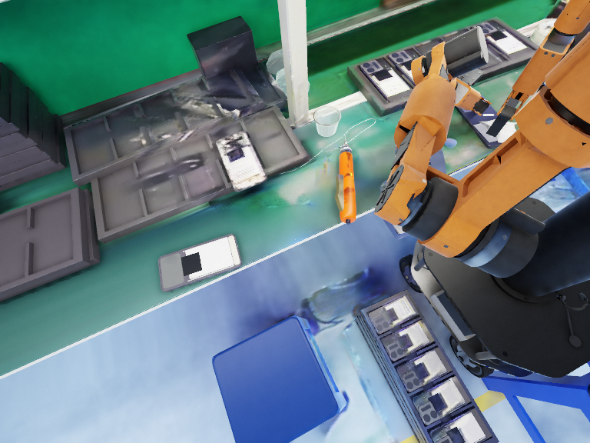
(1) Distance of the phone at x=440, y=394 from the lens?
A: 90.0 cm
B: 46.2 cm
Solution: A
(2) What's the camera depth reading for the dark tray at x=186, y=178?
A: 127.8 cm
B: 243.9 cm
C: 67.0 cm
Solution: C
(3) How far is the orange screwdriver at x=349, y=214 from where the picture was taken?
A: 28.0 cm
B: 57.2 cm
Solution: B
